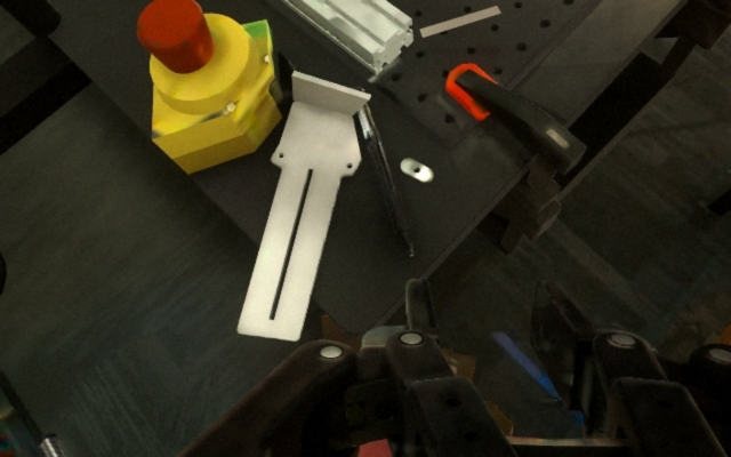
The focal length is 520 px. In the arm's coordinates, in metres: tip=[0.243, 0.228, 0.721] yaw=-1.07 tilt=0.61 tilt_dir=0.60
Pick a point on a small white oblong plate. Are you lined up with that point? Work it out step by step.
Small white oblong plate: at (424, 175)
Going straight down, the gripper lands at: (441, 383)
Error right in the image: about -0.017 m
Error up in the image: about 0.115 m
Image right, in the arm's axes = (cos(yaw), sin(yaw)) = (cos(-1.07), sin(-1.07)) = (0.480, -0.877)
Image up, in the arm's axes = (-sin(yaw), cos(yaw)) = (0.877, 0.480)
Move = error right * image right + error up * image up = -0.017 * (0.480, -0.877) + 0.115 * (0.877, 0.480) = (0.093, 0.070) m
New position = tip + move = (0.243, 0.228) + (0.093, 0.070) = (0.336, 0.298) m
Length of the move = sqrt(0.093^2 + 0.070^2) = 0.116 m
Lined up (within 0.02 m)? 0.116 >= 0.02, so no
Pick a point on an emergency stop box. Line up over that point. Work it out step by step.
Emergency stop box: at (216, 62)
Going straight down, the gripper lands at: (441, 383)
Error right in the image: about -0.142 m
Error up in the image: about 0.169 m
Image right, in the arm's axes = (cos(yaw), sin(yaw)) = (cos(-1.07), sin(-1.07)) = (0.480, -0.877)
Image up, in the arm's axes = (-sin(yaw), cos(yaw)) = (0.877, 0.480)
Move = error right * image right + error up * image up = -0.142 * (0.480, -0.877) + 0.169 * (0.877, 0.480) = (0.080, 0.206) m
New position = tip + move = (0.243, 0.228) + (0.080, 0.206) = (0.323, 0.434) m
Length of the move = sqrt(0.080^2 + 0.206^2) = 0.221 m
Lined up already (within 0.02 m)? 0.221 >= 0.02, so no
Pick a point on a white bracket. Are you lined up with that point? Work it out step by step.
White bracket: at (319, 126)
Going straight down, the gripper lands at: (441, 383)
Error right in the image: about -0.090 m
Error up in the image: about 0.156 m
Image right, in the arm's axes = (cos(yaw), sin(yaw)) = (cos(-1.07), sin(-1.07)) = (0.480, -0.877)
Image up, in the arm's axes = (-sin(yaw), cos(yaw)) = (0.877, 0.480)
Move = error right * image right + error up * image up = -0.090 * (0.480, -0.877) + 0.156 * (0.877, 0.480) = (0.094, 0.154) m
New position = tip + move = (0.243, 0.228) + (0.094, 0.154) = (0.337, 0.382) m
Length of the move = sqrt(0.094^2 + 0.154^2) = 0.180 m
Lined up (within 0.02 m)? 0.180 >= 0.02, so no
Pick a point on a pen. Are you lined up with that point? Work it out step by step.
Pen: at (384, 178)
Going straight down, the gripper lands at: (441, 383)
Error right in the image: about -0.043 m
Error up in the image: about 0.111 m
Image right, in the arm's axes = (cos(yaw), sin(yaw)) = (cos(-1.07), sin(-1.07)) = (0.480, -0.877)
Image up, in the arm's axes = (-sin(yaw), cos(yaw)) = (0.877, 0.480)
Move = error right * image right + error up * image up = -0.043 * (0.480, -0.877) + 0.111 * (0.877, 0.480) = (0.077, 0.091) m
New position = tip + move = (0.243, 0.228) + (0.077, 0.091) = (0.320, 0.319) m
Length of the move = sqrt(0.077^2 + 0.091^2) = 0.119 m
Lined up (within 0.02 m)? 0.119 >= 0.02, so no
